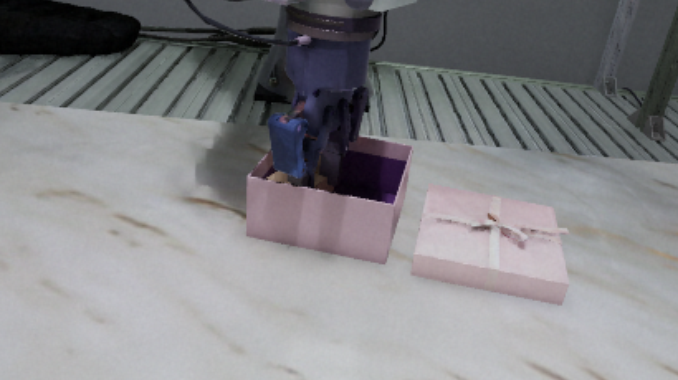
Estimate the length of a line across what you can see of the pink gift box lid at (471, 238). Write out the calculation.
Physical size ≈ 15.0 cm
Edge pixels: (418, 228), (563, 257)
Size in pixels = √((563 − 418)² + (257 − 228)²) = 148 px
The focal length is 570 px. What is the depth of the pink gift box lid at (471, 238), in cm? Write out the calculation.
Distance from the camera = focal length × physical size / size in pixels = 570 × 15.0 / 148 = 57.8 cm
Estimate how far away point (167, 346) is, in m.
0.43
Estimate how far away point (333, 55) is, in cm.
48.0
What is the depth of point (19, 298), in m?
0.45
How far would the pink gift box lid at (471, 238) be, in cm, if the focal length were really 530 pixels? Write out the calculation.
Distance from the camera = focal length × physical size / size in pixels = 530 × 15.0 / 148 = 53.7 cm
